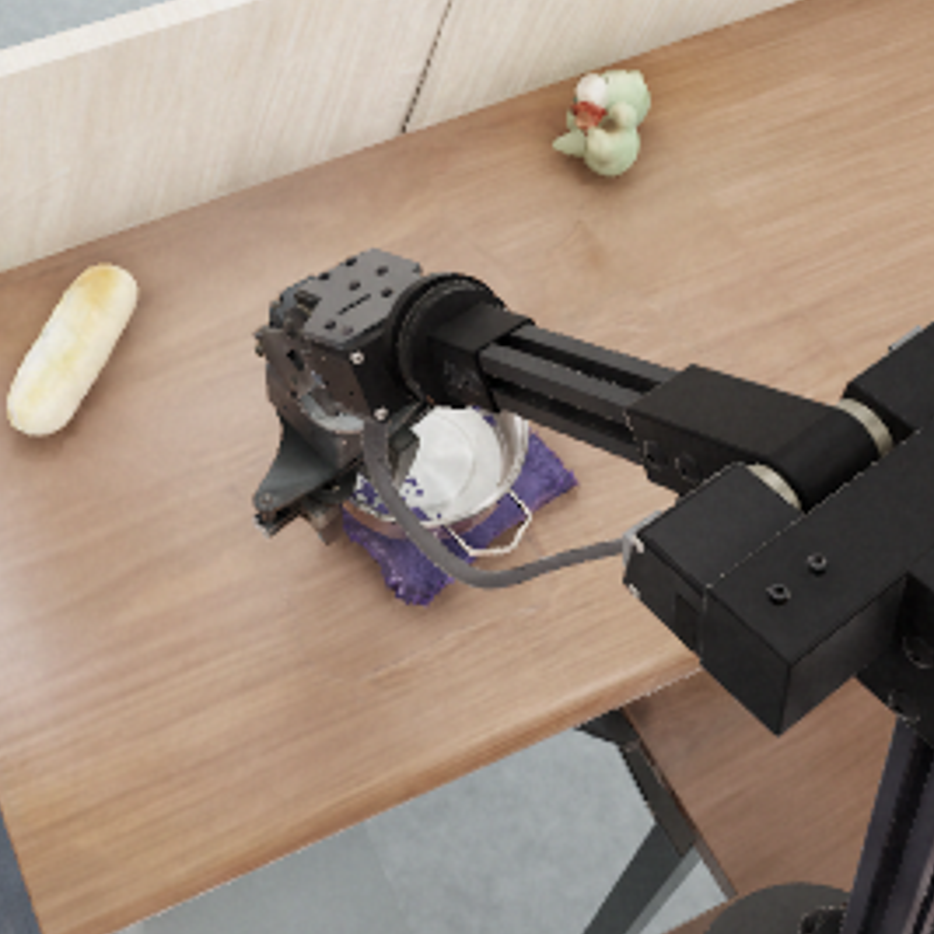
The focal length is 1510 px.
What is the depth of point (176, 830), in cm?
66.4
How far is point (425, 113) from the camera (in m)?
0.86
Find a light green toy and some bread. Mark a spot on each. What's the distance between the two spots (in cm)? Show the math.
Light green toy: pixel (606, 117), depth: about 85.5 cm
Bread: pixel (75, 355), depth: about 75.0 cm
Difference across the image: about 30.3 cm
Depth difference = 85.5 - 75.0 = 10.5 cm
Total distance = sqrt(difference across the image^2 + depth difference^2) = sqrt(30.3^2 + 10.5^2) = 32.1 cm
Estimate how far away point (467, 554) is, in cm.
73.2
